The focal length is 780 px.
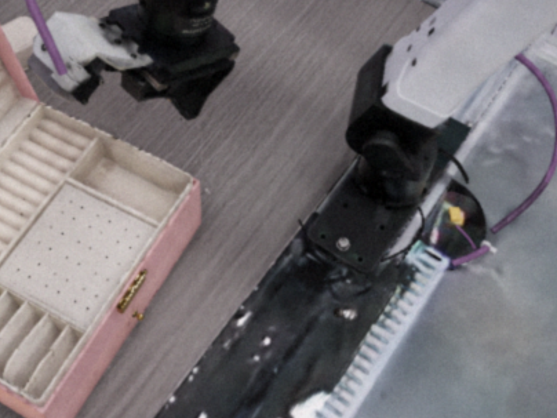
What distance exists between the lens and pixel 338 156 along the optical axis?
79.7 cm

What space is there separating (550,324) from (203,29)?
1.334 ft

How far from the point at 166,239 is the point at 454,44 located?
0.283 meters

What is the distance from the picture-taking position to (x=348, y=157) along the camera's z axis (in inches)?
31.36

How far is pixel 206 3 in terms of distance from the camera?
1.823 feet

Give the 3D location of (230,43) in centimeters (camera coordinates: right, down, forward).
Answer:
(-3.7, -13.0, 60.5)

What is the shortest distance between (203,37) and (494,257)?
1.157ft

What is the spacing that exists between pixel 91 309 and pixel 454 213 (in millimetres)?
358

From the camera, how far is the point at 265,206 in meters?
0.763

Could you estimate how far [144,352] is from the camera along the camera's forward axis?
0.683 metres

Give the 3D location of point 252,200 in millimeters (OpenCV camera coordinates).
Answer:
(-25, -8, 765)

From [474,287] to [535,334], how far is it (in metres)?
0.064

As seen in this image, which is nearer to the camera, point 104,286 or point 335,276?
point 104,286

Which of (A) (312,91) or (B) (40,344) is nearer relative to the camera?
(B) (40,344)

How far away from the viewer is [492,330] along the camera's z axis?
71.6 centimetres

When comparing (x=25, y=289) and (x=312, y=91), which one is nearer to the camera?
(x=25, y=289)

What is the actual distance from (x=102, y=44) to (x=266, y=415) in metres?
0.331

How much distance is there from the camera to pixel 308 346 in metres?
0.695

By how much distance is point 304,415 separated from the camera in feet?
2.184

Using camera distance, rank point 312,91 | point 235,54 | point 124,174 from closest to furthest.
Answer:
1. point 235,54
2. point 124,174
3. point 312,91

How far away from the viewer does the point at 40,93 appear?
2.667 ft

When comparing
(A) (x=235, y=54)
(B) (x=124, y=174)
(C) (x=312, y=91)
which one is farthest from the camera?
(C) (x=312, y=91)

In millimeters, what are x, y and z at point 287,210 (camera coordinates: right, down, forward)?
(8, 1, 762)
